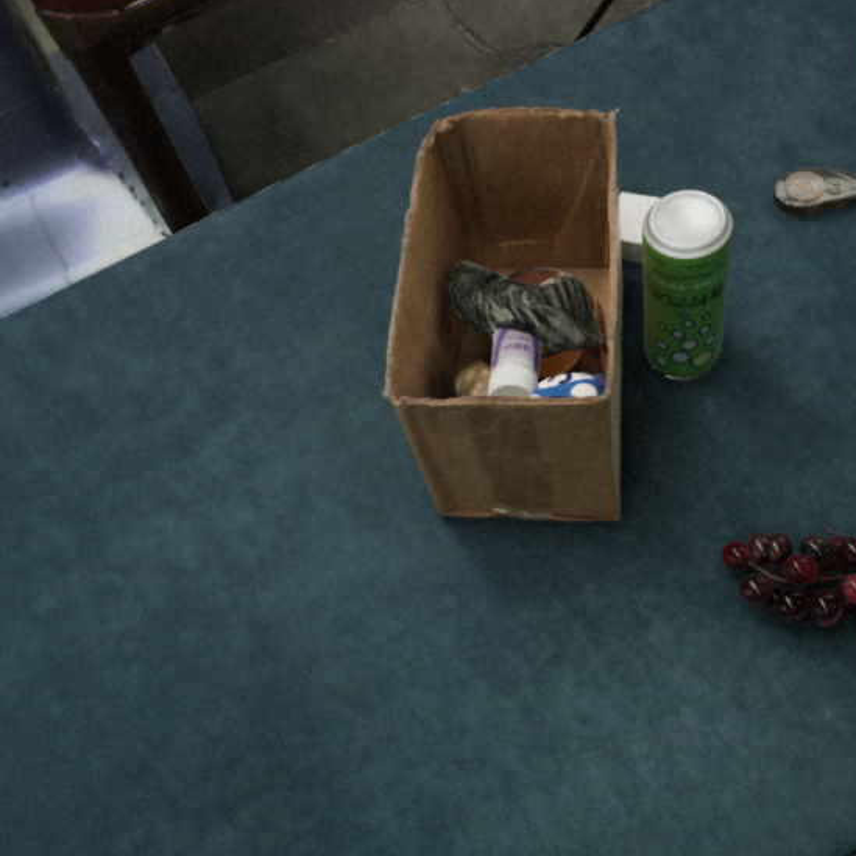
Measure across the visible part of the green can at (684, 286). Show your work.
Actual size ≈ 5.6 cm
Endpoints: (644, 286), (728, 286)
Size in pixels = 728 − 644 = 84 px
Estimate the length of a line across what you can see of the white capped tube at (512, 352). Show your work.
Actual size ≈ 3.2 cm
Endpoints: (492, 350), (540, 355)
Size in pixels = √((540 − 492)² + (355 − 350)²) = 48 px
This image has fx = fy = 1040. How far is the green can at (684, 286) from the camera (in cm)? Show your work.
Distance from the camera = focal length × actual size ÷ size in pixels = 1040 × 5.6 ÷ 84 = 69.3 cm
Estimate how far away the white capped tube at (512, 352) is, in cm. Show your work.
Distance from the camera = focal length × actual size ÷ size in pixels = 1040 × 3.2 ÷ 48 = 69.3 cm
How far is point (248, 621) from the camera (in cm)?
72.9
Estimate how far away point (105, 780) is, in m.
0.688
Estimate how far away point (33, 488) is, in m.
0.808
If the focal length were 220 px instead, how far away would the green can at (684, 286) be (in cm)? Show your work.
Distance from the camera = focal length × actual size ÷ size in pixels = 220 × 5.6 ÷ 84 = 14.7 cm
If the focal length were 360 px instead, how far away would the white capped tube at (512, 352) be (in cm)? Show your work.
Distance from the camera = focal length × actual size ÷ size in pixels = 360 × 3.2 ÷ 48 = 24.0 cm
